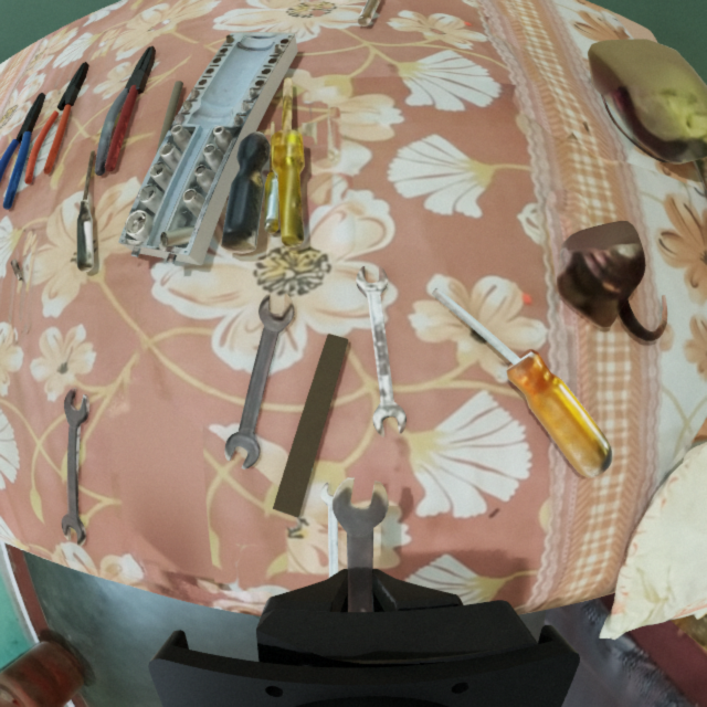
Q1. Is the gray wrench @ (75, 521) within a radius of 0.5m around the gripper fingertips?
1. Yes
2. No
A1. 1

Q2. Aligning with the black thick screwdriver @ (250, 203). Lateral correction? Vertical correction?
1. left by 0.065m / down by 0.202m
2. right by 0.065m / up by 0.202m
3. left by 0.065m / up by 0.202m
4. right by 0.065m / down by 0.202m
A2. 3

Q3. Estimate how much forward motion is left before the fingertips draw level with the black thick screwdriver @ (250, 203).
1. 0.034m
2. 0.019m
A3. 1

